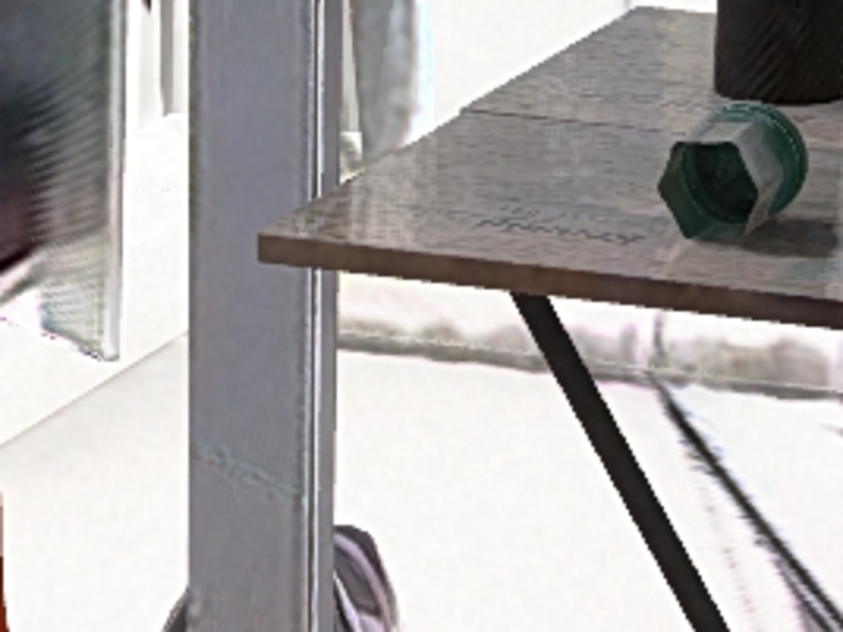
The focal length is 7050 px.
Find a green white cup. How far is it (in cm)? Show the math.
Pixel: (725, 199)
Endpoints: (676, 222), (792, 120)
Span in pixels = sqrt((792 - 676)^2 + (222 - 120)^2) = 154 px
Real span ≈ 8.7 cm
Distance = focal length * real span / span in pixels = 7050 * 8.7 / 154 = 398.3 cm
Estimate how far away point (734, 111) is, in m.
3.800
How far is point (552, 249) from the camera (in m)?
3.752
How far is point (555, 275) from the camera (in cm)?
371.5
